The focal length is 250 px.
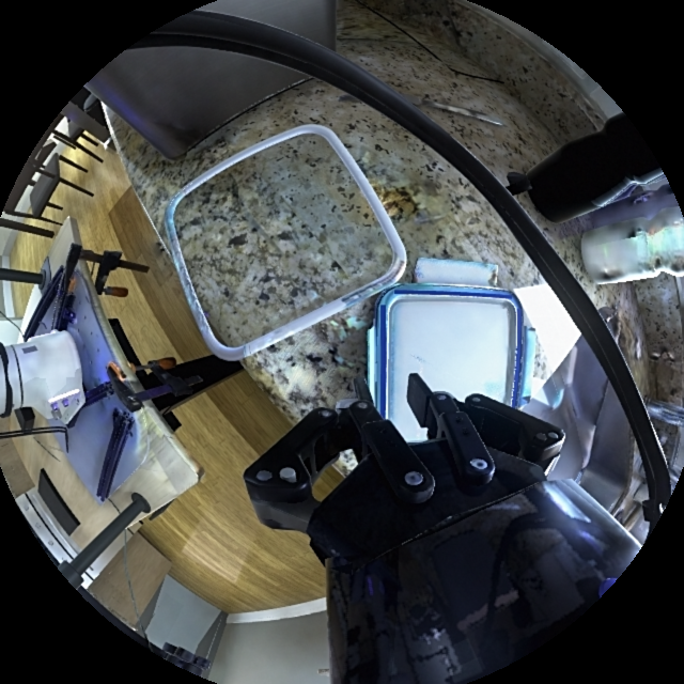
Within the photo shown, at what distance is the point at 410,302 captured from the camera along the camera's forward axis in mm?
231

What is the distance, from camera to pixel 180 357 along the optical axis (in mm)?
1146

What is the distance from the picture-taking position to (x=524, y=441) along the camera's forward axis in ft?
0.262

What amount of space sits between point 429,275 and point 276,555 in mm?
1956

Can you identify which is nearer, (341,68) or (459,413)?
(341,68)

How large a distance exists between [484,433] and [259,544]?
1.875 metres

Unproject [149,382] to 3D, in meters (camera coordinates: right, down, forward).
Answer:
(-0.417, 0.087, 0.425)

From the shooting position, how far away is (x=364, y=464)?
0.268ft

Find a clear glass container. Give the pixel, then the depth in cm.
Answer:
(254, 285), 22.7 cm

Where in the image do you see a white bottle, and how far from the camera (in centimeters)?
(599, 251), 19.4 centimeters

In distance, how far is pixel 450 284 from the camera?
0.225 meters

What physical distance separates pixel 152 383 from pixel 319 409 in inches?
20.31

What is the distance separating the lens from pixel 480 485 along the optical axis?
6.3 centimetres

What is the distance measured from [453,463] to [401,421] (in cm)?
16.9

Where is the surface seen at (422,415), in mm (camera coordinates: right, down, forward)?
(46, 42, 134)

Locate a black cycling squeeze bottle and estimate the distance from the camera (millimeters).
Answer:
(556,190), 175 millimeters

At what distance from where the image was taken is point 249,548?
4.145 feet

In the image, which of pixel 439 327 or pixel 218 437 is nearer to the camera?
pixel 439 327

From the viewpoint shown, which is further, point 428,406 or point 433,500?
point 428,406

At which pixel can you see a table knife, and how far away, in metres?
(462, 111), 0.208 metres

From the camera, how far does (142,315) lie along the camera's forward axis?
112.3 cm
